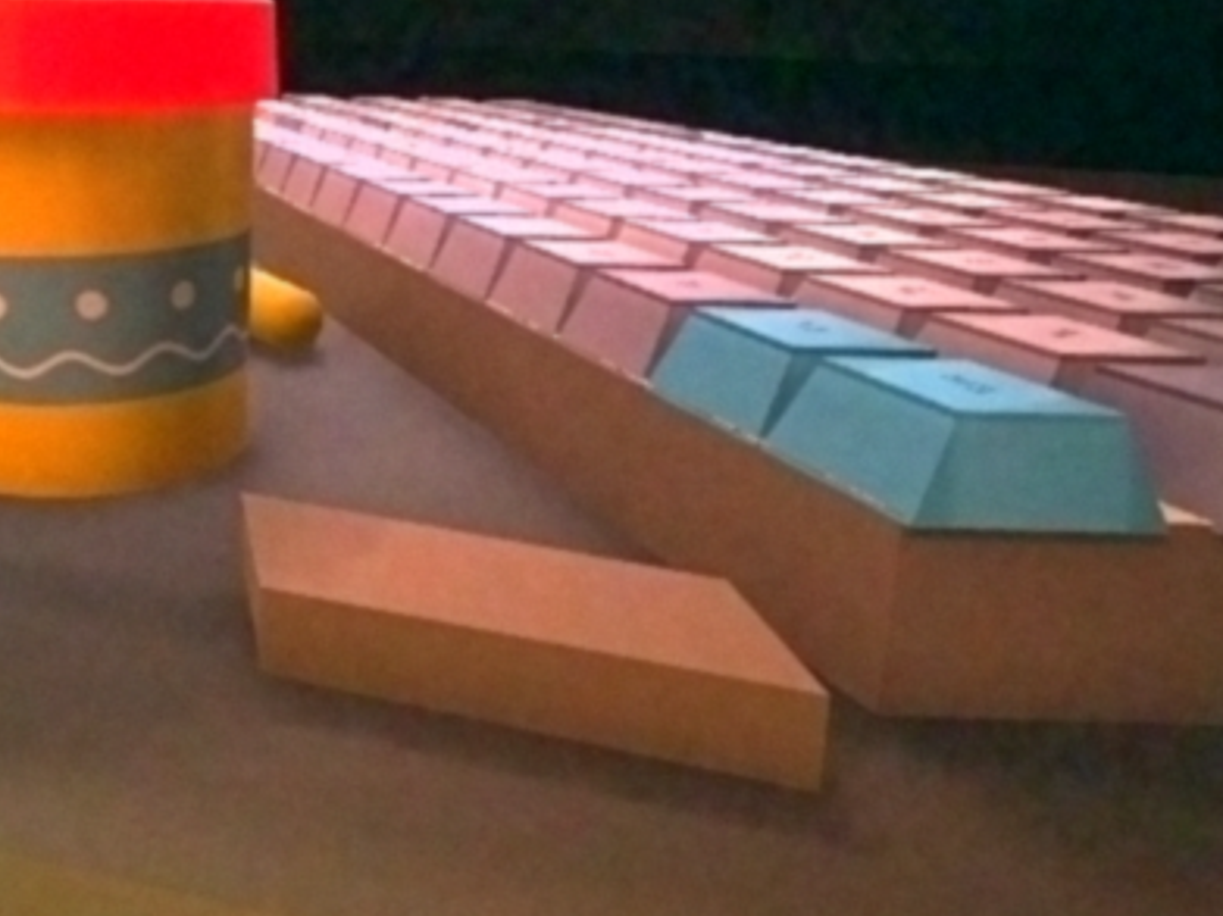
<question>The lidded container at pixel (57, 314) and the small rectangular block at pixel (692, 633): which of them is farther from the lens?</question>
<answer>lidded container</answer>
<question>Can you estimate how long the small rectangular block at pixel (692, 633) is, in centimetres? Digits only.</question>
<answer>4.6</answer>
